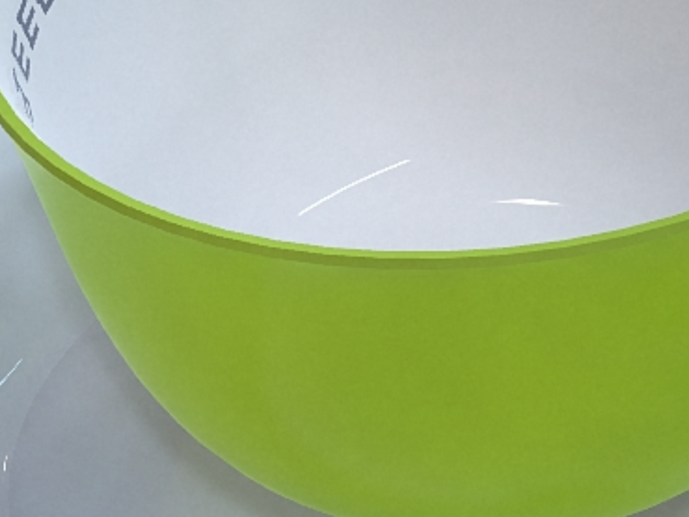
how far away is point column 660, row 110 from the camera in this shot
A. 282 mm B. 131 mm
A. 282 mm
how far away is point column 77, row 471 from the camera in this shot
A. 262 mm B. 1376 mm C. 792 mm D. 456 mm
A. 262 mm
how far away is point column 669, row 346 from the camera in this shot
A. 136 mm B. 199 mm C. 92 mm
B. 199 mm
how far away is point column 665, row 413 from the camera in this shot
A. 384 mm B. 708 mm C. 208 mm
C. 208 mm
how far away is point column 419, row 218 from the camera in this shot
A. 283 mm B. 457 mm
A. 283 mm
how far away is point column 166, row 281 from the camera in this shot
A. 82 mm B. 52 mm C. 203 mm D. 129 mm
C. 203 mm
